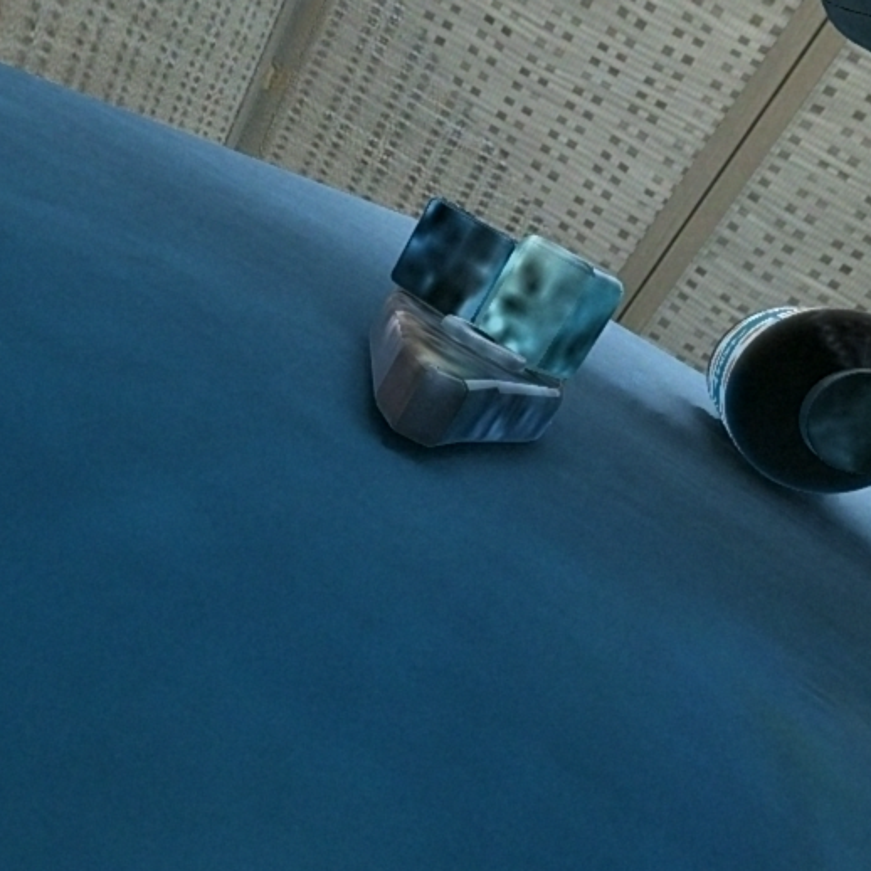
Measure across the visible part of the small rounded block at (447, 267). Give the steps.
True size ≈ 1.8 cm
Edge pixels: (427, 304), (476, 217)
Apparent size = √((476 − 427)² + (304 − 217)²) = 100 px
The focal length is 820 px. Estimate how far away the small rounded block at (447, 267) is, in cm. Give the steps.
Depth = focal length × true size ÷ apparent size = 820 × 1.8 ÷ 100 = 14.8 cm
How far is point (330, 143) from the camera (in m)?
0.971
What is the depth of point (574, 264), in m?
0.139
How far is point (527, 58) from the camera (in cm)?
89.8
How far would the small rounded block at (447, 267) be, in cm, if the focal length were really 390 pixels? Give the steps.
Depth = focal length × true size ÷ apparent size = 390 × 1.8 ÷ 100 = 7.0 cm
